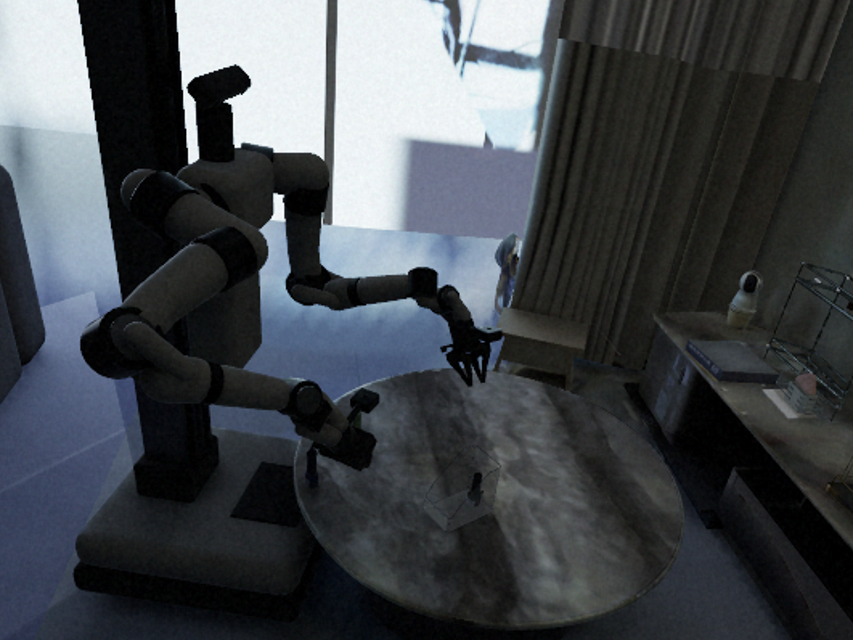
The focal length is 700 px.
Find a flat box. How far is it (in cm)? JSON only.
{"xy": [722, 356], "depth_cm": 210.7}
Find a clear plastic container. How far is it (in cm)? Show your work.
Location: (447, 504)
Opposite edges: (438, 524), (494, 459)
Size in pixels = sqrt((494 - 438)^2 + (524 - 459)^2) = 86 px
Physical size: about 17.6 cm
Depth = focal length * physical size / size in pixels = 700 * 17.6 / 86 = 143.3 cm
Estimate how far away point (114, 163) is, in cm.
120.0
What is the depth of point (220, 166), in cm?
119.4
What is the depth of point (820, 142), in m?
2.29
